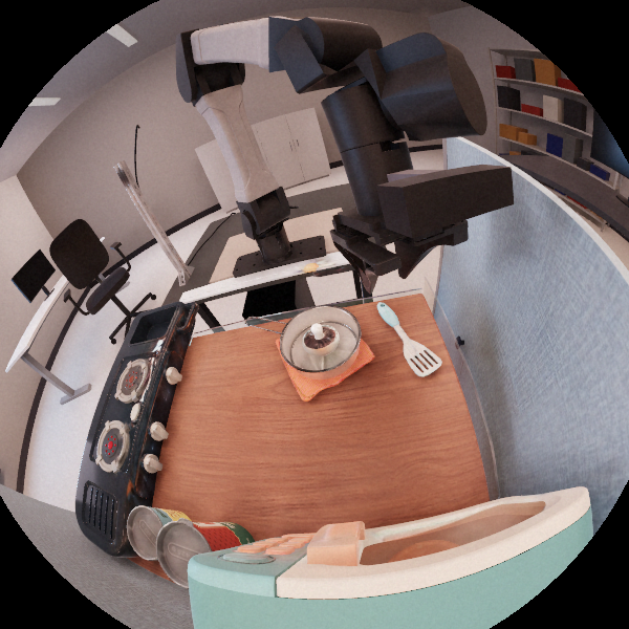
Prompt: How far away does the dark toy stove seen at 131,390 sit from the point where this was shot?
1) 465 millimeters
2) 746 millimeters
3) 181 millimeters
4) 290 millimeters
Response: 4) 290 millimeters

Prompt: Tell me how much more distant the orange cloth seen at 306,389 is than point 354,564.
1) 203 millimeters
2) 738 millimeters
3) 387 millimeters
4) 107 millimeters
Response: 1) 203 millimeters

Prompt: Between the round silver cookware seen at 343,358 and point 354,564, what's the distance?
1) 855 millimeters
2) 443 millimeters
3) 229 millimeters
Response: 3) 229 millimeters

Prompt: At what distance from the camera does the round silver cookware seen at 343,358 appear?
1) 461 millimeters
2) 291 millimeters
Response: 2) 291 millimeters

Prompt: Looking from the camera, how much further away is point 203,305 than point 299,322?
1) 162 millimeters
2) 330 millimeters
Response: 2) 330 millimeters

